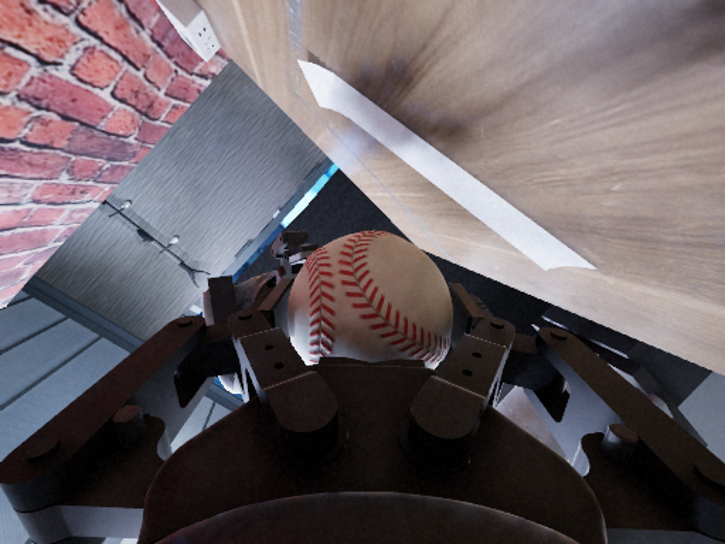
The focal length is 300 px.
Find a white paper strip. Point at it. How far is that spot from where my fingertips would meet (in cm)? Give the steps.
Where the fingertips would meet: pixel (370, 296), depth ≈ 15.4 cm
White paper strip: pixel (489, 201), depth ≈ 30.4 cm
Forward = object depth − fingertip depth = 30.4 − 15.4 = 15.0 cm
Right of the fingertips ≈ 12.5 cm
Down from the fingertips ≈ -8.4 cm
Distance = √(forward² + right² + down²) = √(15.0² + 12.5² + (-8.4)²) = 21.3 cm
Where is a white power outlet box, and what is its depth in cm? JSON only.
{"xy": [200, 38], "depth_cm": 56.0}
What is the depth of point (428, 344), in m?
0.11
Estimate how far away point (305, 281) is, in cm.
11.6
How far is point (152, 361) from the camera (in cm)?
8.2
